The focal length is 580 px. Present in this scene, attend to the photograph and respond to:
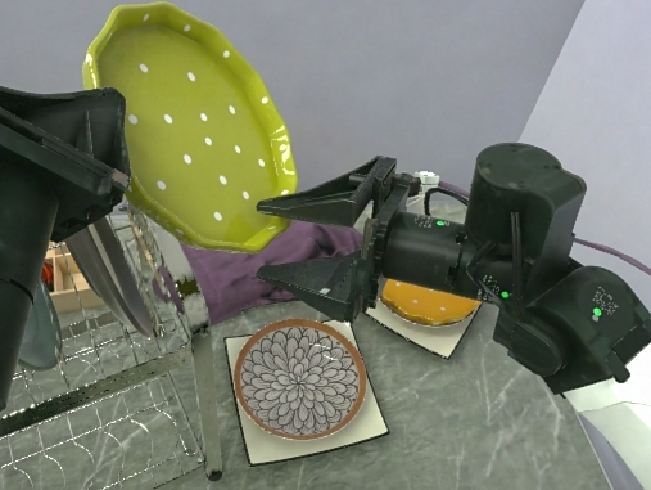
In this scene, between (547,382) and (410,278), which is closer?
(547,382)

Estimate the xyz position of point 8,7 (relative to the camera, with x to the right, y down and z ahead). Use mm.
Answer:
(-429, -321, 788)

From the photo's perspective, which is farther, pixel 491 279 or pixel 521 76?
pixel 521 76

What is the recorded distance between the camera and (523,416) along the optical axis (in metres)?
0.934

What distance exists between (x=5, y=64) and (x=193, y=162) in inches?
23.71

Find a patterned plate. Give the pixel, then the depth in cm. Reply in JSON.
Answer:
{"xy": [313, 389], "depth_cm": 90.0}

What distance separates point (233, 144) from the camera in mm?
469

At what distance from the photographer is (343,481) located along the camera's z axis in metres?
0.831

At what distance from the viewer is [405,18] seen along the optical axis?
0.893m

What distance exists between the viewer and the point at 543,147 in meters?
1.057

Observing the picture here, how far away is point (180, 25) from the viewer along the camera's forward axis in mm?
451

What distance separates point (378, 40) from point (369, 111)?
0.455ft

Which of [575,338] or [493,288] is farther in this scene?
[493,288]

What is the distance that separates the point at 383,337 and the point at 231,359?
0.264 m

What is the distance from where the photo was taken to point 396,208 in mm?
447

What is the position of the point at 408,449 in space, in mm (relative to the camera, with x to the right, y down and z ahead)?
(127, 311, 874)

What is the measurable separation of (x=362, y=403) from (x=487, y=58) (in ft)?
1.969

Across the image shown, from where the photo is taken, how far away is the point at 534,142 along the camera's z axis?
108.2cm
